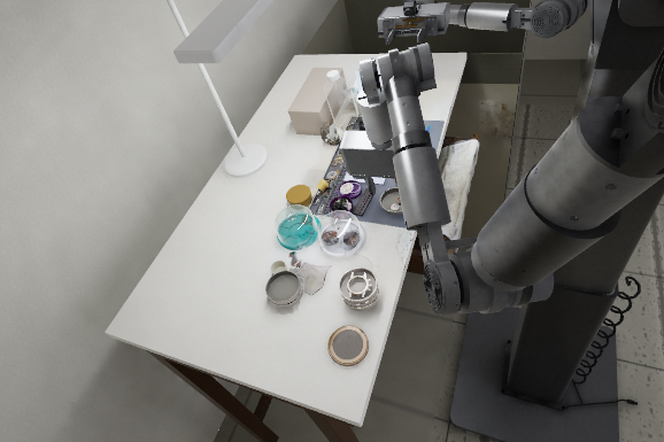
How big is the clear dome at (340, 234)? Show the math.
True size ≈ 8.8 cm
Opposite edges: (332, 211), (346, 252)
Size in pixels = √((346 - 332)² + (252 - 211)²) = 43 px
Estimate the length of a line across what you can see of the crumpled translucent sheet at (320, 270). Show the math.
True size ≈ 5.9 cm
Opposite edges: (304, 281), (330, 265)
Size in pixels = √((330 - 304)² + (281 - 265)²) = 31 px
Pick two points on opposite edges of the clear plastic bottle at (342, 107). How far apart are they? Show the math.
True size ≈ 12.0 cm
Opposite edges: (334, 81), (349, 125)
Size in pixels = √((349 - 334)² + (125 - 81)²) = 46 px
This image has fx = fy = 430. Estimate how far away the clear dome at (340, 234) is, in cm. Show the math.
Depth = focal length · true size / size in pixels = 430 · 8.8 / 43 = 88.0 cm
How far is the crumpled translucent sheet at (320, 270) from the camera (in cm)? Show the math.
Depth = focal length · true size / size in pixels = 430 · 5.9 / 31 = 81.8 cm
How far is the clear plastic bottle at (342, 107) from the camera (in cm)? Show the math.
Depth = focal length · true size / size in pixels = 430 · 12.0 / 46 = 112.2 cm
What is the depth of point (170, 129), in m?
1.22
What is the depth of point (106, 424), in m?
1.15
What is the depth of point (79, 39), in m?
0.94
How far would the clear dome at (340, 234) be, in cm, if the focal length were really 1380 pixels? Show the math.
Depth = focal length · true size / size in pixels = 1380 · 8.8 / 43 = 282.4 cm
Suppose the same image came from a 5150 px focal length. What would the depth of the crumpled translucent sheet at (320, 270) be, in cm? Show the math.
Depth = focal length · true size / size in pixels = 5150 · 5.9 / 31 = 980.2 cm
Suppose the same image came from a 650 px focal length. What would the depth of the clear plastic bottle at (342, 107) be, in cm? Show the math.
Depth = focal length · true size / size in pixels = 650 · 12.0 / 46 = 169.6 cm
